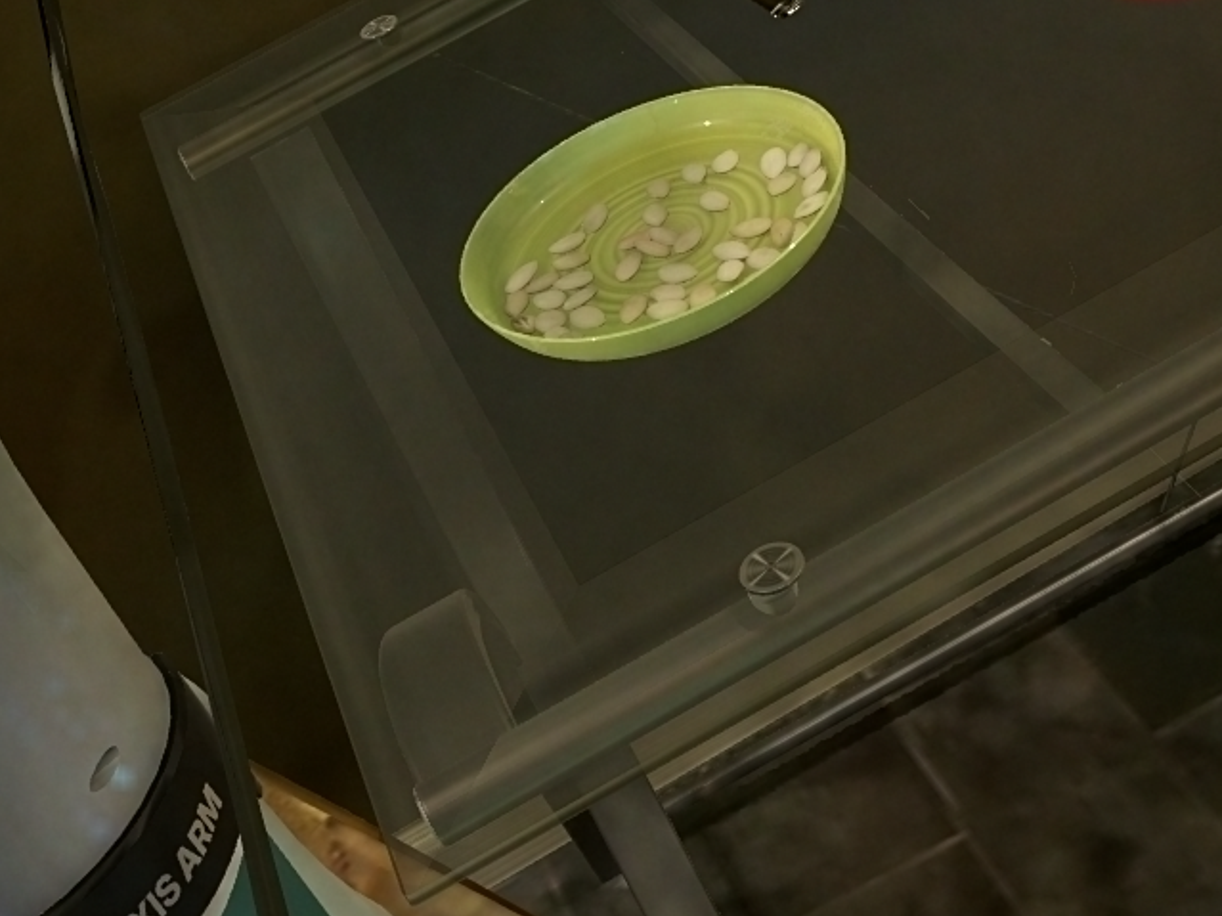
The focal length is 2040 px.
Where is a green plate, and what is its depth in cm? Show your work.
Location: (601, 150)
Endpoints: (478, 315), (841, 134)
Size in the image = sqrt((841 - 478)**2 + (315 - 134)**2) = 406 px
Physical size ~ 18.3 cm
Distance = focal length * physical size / size in the image = 2040 * 18.3 / 406 = 92.0 cm
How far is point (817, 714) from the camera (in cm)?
160.1
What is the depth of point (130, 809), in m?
0.528
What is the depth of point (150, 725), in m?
0.542
